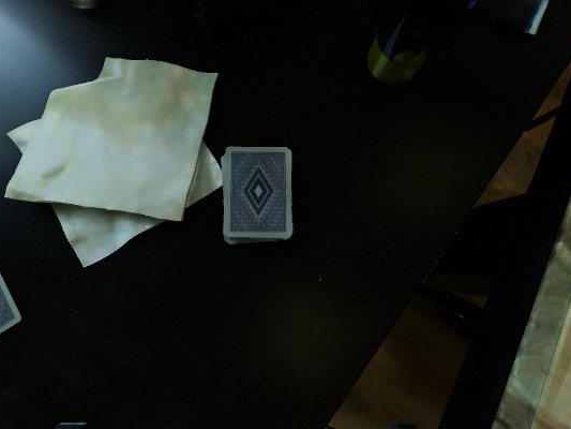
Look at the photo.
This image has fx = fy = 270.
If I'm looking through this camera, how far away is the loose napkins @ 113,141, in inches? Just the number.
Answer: 10.0
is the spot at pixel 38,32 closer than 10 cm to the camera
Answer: Nope.
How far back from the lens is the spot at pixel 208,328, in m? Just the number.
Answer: 0.246
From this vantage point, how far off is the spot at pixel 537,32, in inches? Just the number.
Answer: 12.7
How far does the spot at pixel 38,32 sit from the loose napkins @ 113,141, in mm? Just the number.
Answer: 174
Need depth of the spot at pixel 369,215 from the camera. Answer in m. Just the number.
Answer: 0.273
